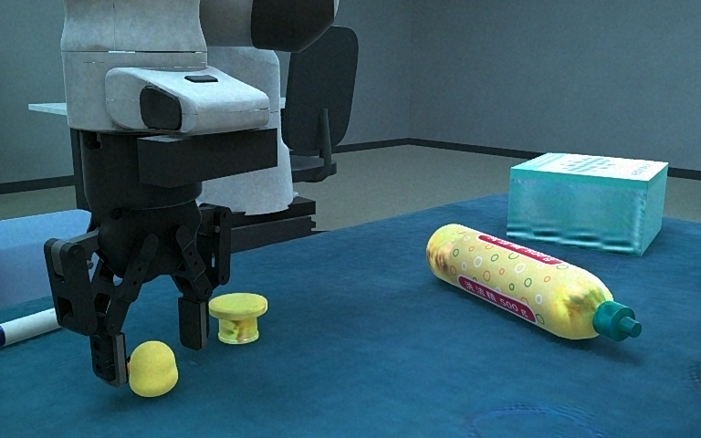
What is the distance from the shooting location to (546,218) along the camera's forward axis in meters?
0.861

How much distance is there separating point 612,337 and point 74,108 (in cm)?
41.3

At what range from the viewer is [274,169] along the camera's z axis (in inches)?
38.46

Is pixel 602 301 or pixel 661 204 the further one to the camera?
pixel 661 204

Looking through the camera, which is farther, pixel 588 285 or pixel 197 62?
pixel 588 285

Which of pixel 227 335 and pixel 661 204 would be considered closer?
pixel 227 335

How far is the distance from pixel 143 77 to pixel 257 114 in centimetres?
6.8

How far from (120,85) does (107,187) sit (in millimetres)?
66

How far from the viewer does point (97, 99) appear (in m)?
0.399

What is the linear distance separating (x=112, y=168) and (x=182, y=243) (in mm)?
74

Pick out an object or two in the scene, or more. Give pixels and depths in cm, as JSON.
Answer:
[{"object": "yellow duck", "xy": [156, 367], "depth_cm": 46.2}, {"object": "white marker pen", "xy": [22, 328], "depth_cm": 55.5}, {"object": "yellow squeeze bottle", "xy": [528, 276], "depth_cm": 58.0}]

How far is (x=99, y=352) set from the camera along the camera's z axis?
1.445 ft

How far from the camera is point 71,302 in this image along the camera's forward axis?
411 millimetres

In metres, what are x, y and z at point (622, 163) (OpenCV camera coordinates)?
(0.364, -0.074, 0.912)

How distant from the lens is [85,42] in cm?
39.3

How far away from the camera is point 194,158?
384 millimetres

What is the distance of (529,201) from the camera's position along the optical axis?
86.8 centimetres

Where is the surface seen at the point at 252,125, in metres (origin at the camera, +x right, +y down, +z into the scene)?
(-0.058, -0.056, 0.407)
